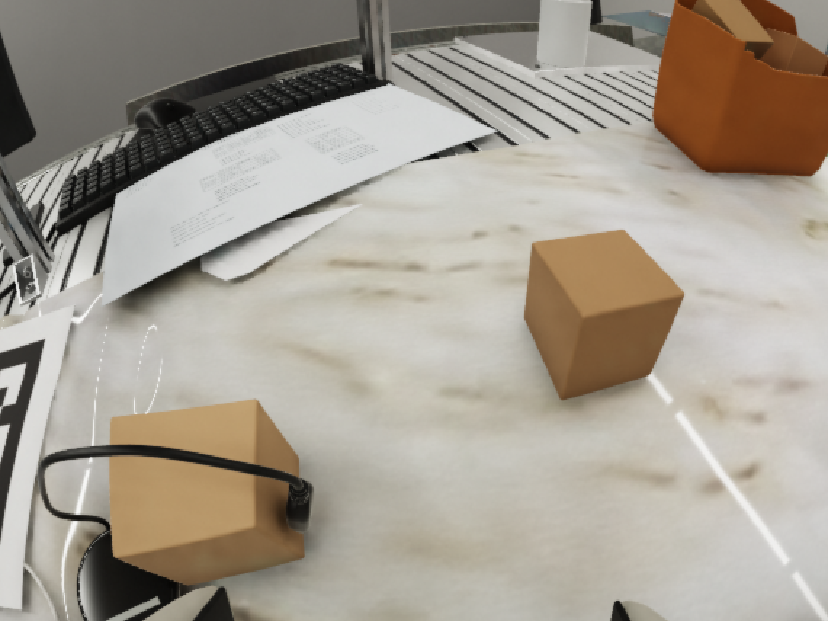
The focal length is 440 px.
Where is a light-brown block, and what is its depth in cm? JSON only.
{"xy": [615, 306], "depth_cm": 16.9}
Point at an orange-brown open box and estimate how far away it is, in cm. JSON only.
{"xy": [713, 64], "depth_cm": 30.2}
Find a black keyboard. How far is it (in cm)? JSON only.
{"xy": [302, 90], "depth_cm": 47.6}
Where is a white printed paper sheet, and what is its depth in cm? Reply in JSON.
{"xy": [207, 194], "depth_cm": 31.7}
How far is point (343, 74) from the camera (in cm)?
50.9
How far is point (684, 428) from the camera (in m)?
0.193
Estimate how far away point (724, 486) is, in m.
0.170
